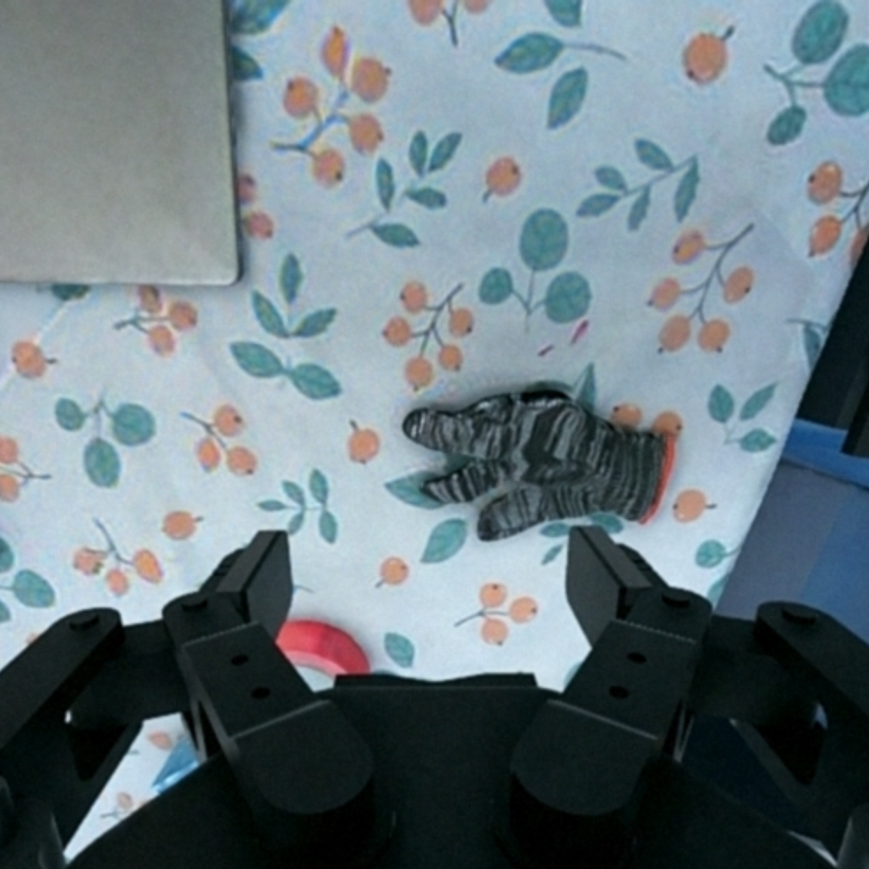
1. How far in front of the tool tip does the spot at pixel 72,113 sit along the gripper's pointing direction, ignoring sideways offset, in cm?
approximately 24.8 cm
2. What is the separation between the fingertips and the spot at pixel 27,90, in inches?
approximately 15.2 in
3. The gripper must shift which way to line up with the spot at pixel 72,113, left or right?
left
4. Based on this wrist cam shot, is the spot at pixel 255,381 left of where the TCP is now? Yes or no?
yes
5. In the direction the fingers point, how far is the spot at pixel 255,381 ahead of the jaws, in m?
approximately 0.261 m
